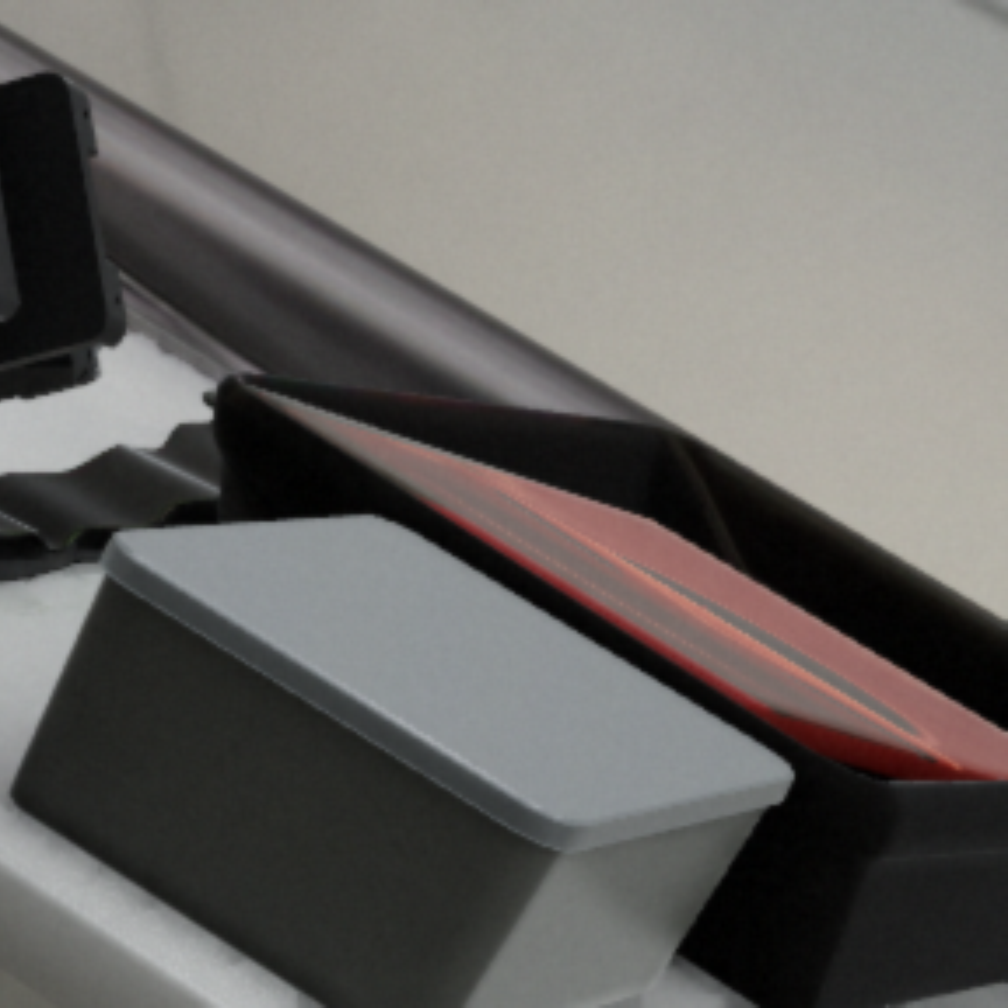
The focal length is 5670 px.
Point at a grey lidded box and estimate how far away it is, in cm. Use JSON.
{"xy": [526, 754], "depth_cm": 141.3}
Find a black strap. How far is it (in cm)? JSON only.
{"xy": [57, 526], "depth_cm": 170.3}
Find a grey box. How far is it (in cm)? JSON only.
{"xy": [239, 834], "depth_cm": 140.5}
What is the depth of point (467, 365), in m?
2.014
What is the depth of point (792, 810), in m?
1.568
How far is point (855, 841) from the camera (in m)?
1.570
